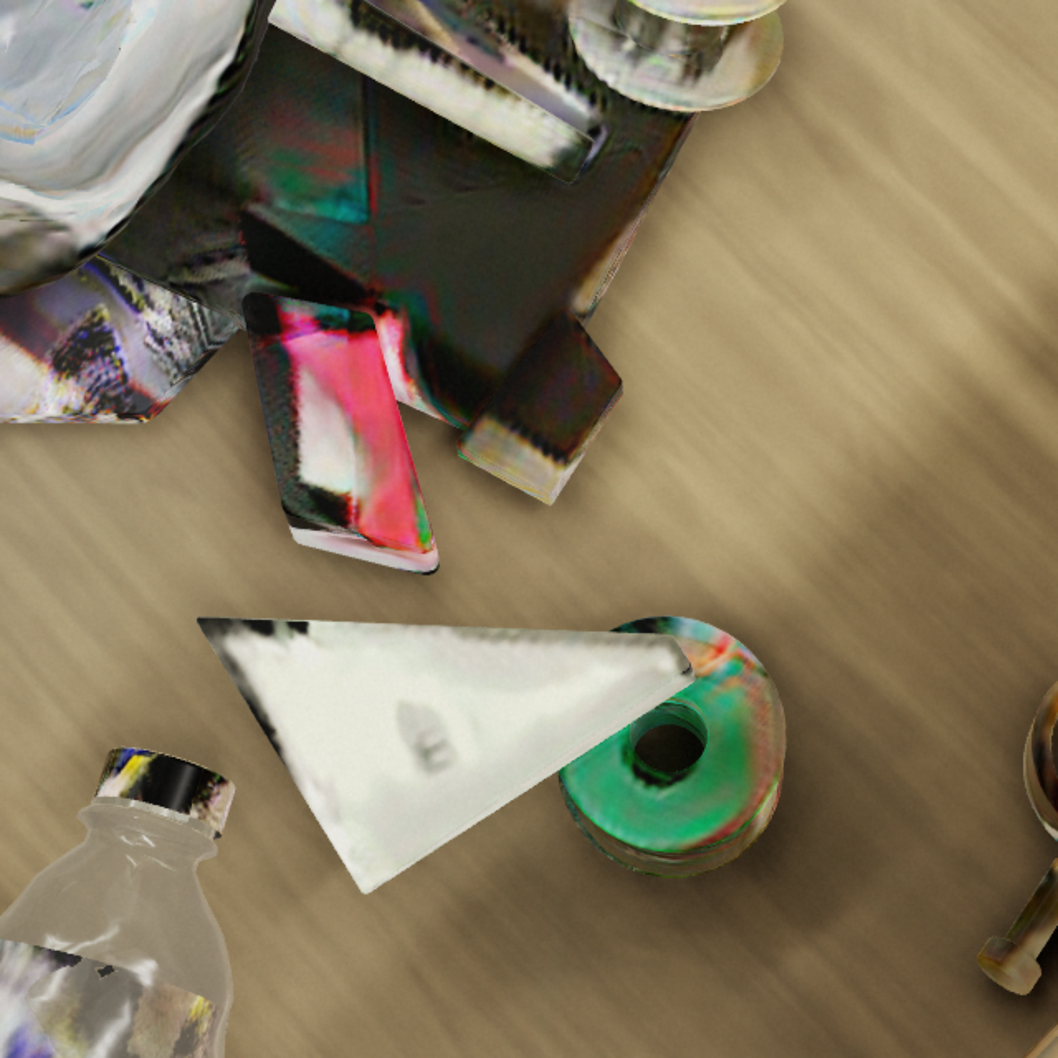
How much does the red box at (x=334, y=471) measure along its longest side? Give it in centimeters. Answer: 7.0
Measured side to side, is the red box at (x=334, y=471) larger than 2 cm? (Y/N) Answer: Y
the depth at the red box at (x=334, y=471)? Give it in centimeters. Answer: 87.2
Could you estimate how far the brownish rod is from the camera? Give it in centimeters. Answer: 83.9
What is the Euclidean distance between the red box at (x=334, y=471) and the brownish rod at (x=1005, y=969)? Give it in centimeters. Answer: 20.7
